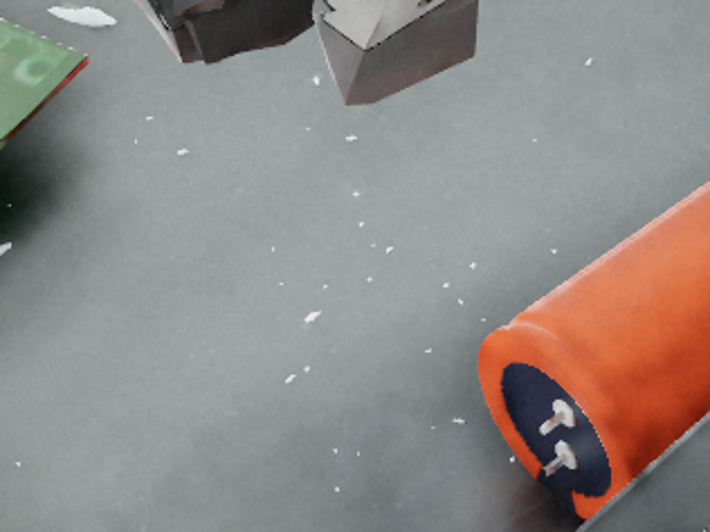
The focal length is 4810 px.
Operator: Work out how far pixel (x=192, y=488) is from the camera's viewpoint. (in inches)
Robot: 29.6
Operator: Give me the depth of pixel (x=297, y=97). (in inches)
Robot: 31.7
Operator: Range to pixel (x=133, y=144)? (in inches)
Robot: 31.5
Operator: How far from the camera would you say pixel (x=657, y=257) is? (in inches)
Robot: 28.7
Operator: Is pixel (x=522, y=200) at less than 24 in from the camera?
Robot: No
